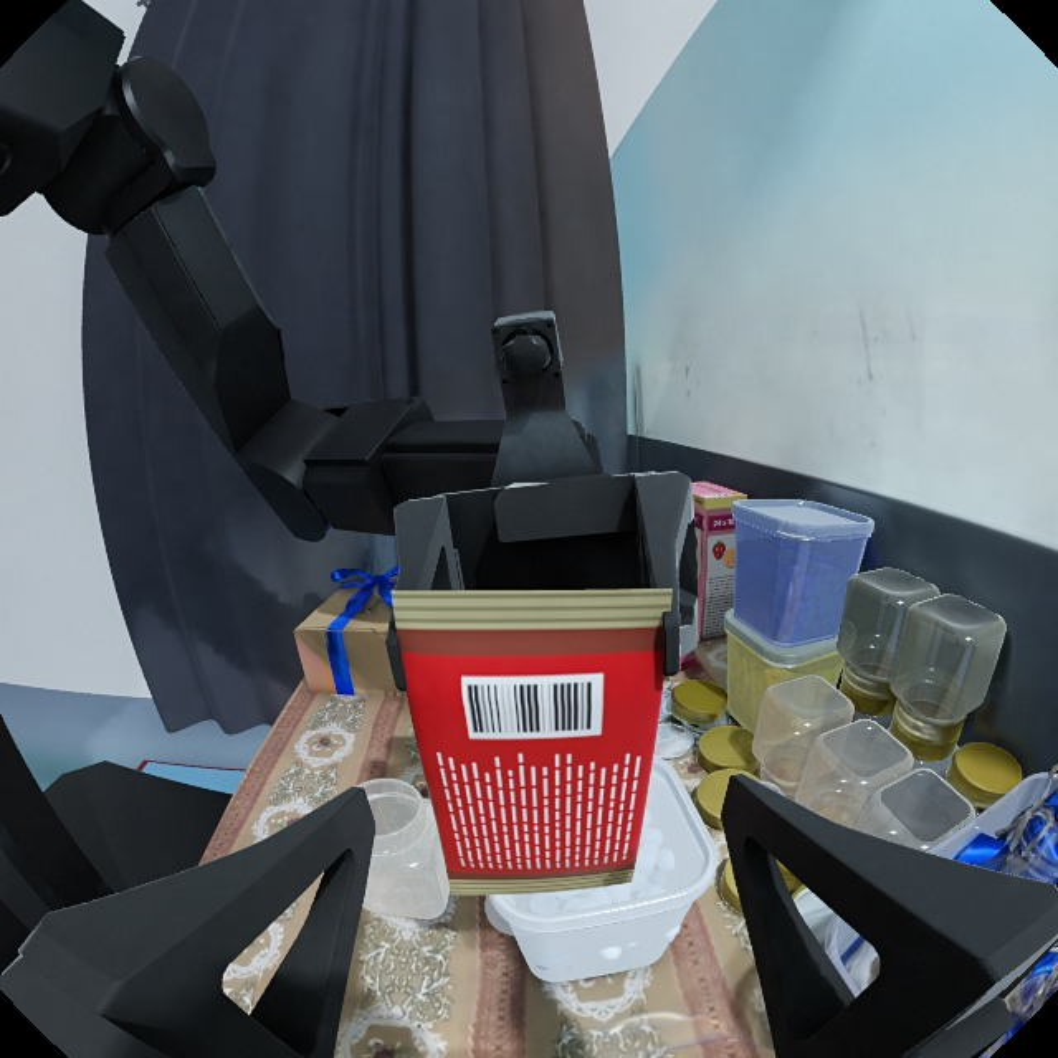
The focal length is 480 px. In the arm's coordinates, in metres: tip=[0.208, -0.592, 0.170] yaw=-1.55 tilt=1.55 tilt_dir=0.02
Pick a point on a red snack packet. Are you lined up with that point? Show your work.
Red snack packet: pixel (528, 771)
Going straight down, the gripper lands at: (562, 1046)
Offset right in the image ≈ -0.005 m
Offset up in the image ≈ 0.020 m
Image right, in the arm's axes = (cos(yaw), sin(yaw)) = (cos(-1.55), sin(-1.55)) = (0.021, -1.000)
Image up, in the arm's axes = (-sin(yaw), cos(yaw)) = (1.000, 0.021)
Move = offset right × image right + offset up × image up = -0.005 × (0.021, -1.000) + 0.020 × (1.000, 0.021) = (0.020, 0.005) m
New position = tip + move = (0.208, -0.592) + (0.020, 0.005) = (0.228, -0.587) m
Distance to move = √(0.020² + 0.005²) = 0.021 m
Lined up (within 0.02 m)? 0.021 ≥ 0.02, so no
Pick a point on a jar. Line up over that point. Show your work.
Jar: pixel (926, 680)
Going straight down, the gripper lands at: (562, 1046)
Offset right in the image ≈ 0.241 m
Offset up in the image ≈ 0.118 m
Image right, in the arm's axes = (cos(yaw), sin(yaw)) = (cos(-1.55), sin(-1.55)) = (0.021, -1.000)
Image up, in the arm's axes = (-sin(yaw), cos(yaw)) = (1.000, 0.021)
Move = offset right × image right + offset up × image up = 0.241 × (0.021, -1.000) + 0.118 × (1.000, 0.021) = (0.123, -0.239) m
New position = tip + move = (0.208, -0.592) + (0.123, -0.239) = (0.331, -0.831) m
Distance to move = √(0.123² + (-0.239)²) = 0.269 m
Lined up to begin with (within 0.02 m)? 0.269 ≥ 0.02, so no
